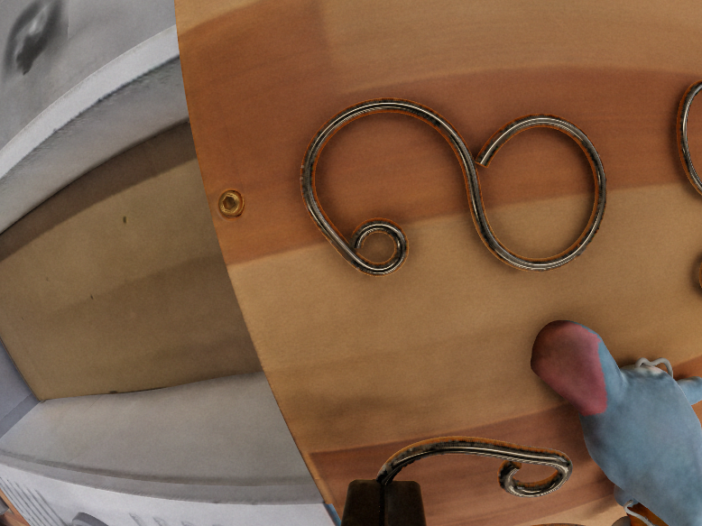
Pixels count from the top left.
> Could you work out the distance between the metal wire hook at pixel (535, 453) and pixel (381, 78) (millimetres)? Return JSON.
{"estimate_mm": 78}
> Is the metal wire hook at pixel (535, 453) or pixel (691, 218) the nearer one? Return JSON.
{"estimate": "metal wire hook at pixel (535, 453)"}
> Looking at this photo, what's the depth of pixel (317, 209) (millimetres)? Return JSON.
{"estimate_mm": 76}
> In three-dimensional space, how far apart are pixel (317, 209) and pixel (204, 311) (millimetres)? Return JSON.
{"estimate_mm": 156}
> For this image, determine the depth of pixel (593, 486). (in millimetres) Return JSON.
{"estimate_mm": 94}
